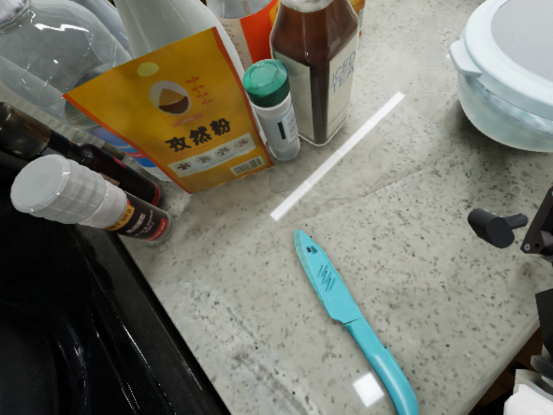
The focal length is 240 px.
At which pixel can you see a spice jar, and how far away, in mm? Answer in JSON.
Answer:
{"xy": [138, 216], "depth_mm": 251}

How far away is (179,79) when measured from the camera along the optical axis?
0.183 metres

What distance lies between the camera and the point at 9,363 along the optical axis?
17.2 cm

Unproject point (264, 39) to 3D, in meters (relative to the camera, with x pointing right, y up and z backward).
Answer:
(-0.012, 0.162, -0.230)

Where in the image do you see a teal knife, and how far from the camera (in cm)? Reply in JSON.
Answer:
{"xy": [367, 335], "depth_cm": 21.9}

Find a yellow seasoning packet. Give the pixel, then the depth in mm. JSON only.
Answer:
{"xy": [148, 101], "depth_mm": 189}

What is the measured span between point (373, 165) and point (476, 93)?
111mm

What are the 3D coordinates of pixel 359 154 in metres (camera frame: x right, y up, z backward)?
(0.104, 0.066, -0.290)

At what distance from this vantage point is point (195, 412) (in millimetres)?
201

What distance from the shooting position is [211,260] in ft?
0.930

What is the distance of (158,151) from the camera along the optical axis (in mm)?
236

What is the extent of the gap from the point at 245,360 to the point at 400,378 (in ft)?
0.481

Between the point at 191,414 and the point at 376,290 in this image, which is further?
the point at 376,290

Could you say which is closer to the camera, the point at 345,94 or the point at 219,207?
the point at 345,94

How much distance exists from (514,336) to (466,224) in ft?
0.349

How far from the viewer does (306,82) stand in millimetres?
213

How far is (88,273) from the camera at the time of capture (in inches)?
9.54

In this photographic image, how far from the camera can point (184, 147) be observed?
238 mm

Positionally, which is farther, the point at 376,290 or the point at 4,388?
the point at 376,290

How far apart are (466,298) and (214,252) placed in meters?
0.268
